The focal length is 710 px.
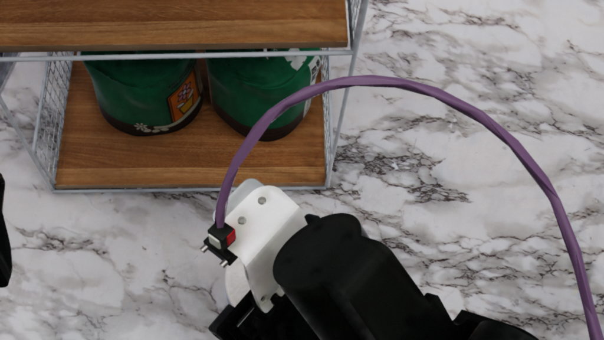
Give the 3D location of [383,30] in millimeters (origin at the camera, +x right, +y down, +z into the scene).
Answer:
(101, -173, 876)

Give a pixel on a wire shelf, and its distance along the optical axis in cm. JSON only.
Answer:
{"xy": [289, 22], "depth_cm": 56.2}

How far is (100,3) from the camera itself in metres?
0.566

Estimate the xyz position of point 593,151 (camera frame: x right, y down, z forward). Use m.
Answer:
(0.337, -0.021, 0.815)

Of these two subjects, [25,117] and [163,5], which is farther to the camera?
[25,117]

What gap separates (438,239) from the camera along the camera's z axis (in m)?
0.761

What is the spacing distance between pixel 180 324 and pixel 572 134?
49.4cm

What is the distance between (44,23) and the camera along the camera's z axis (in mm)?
556

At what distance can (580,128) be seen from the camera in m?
0.828

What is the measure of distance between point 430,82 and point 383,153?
4.54 inches

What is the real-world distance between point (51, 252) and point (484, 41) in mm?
564

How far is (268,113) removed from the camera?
1.326 feet

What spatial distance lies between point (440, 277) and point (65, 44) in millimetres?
437

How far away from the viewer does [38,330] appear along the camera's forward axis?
70.1 centimetres

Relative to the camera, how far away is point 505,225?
77.1 cm

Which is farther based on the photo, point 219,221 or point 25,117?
point 25,117

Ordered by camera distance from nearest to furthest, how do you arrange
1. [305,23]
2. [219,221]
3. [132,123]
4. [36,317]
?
1. [219,221]
2. [305,23]
3. [36,317]
4. [132,123]

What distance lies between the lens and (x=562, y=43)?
34.62 inches
